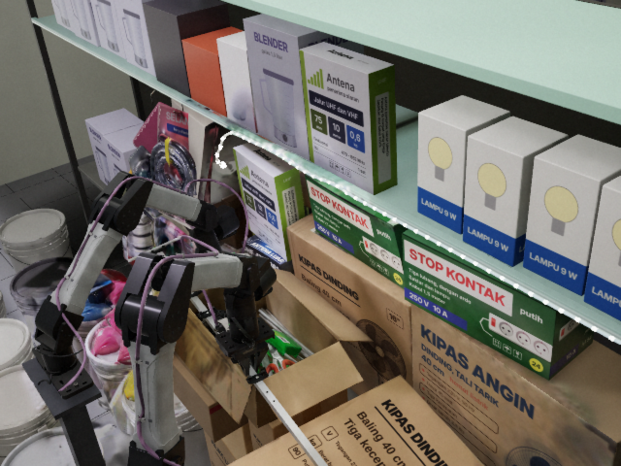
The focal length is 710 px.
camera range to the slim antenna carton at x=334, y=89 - 4.5 ft
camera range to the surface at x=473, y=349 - 4.2 ft
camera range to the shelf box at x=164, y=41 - 6.2 ft
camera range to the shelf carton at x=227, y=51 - 5.4 ft
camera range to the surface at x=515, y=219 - 3.6 ft
